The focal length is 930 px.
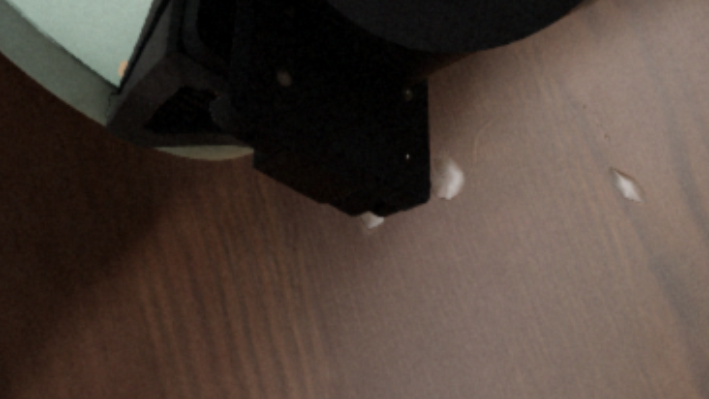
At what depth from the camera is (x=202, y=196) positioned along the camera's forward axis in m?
0.47

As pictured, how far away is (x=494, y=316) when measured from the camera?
48.1cm

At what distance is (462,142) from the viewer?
51.3 cm

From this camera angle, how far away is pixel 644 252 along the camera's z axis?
51.6 cm

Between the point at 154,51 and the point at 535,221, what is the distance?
307 mm

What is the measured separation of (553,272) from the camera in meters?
0.50

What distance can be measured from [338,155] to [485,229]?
0.29 metres

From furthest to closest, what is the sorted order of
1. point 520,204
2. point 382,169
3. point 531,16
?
1. point 520,204
2. point 382,169
3. point 531,16

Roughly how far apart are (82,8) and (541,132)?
281 millimetres

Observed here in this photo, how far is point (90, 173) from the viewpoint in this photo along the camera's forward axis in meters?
0.46

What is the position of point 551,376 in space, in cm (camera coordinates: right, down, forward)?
(10.1, 9.1, 47.6)

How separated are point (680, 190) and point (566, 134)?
75 mm

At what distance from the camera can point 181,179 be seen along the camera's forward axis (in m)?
0.47

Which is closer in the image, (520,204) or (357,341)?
(357,341)

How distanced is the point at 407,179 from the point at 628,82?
14.19 inches

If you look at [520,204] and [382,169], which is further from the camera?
[520,204]

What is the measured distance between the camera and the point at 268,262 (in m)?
0.46

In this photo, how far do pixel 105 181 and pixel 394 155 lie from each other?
0.26m

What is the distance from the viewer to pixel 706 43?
582 millimetres

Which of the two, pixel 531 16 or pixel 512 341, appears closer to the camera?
pixel 531 16

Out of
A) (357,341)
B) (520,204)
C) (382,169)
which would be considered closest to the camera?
(382,169)

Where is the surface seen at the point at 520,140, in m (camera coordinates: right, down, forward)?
(0.094, -0.034, 0.523)

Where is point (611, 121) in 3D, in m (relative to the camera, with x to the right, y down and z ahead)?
(0.151, -0.046, 0.543)
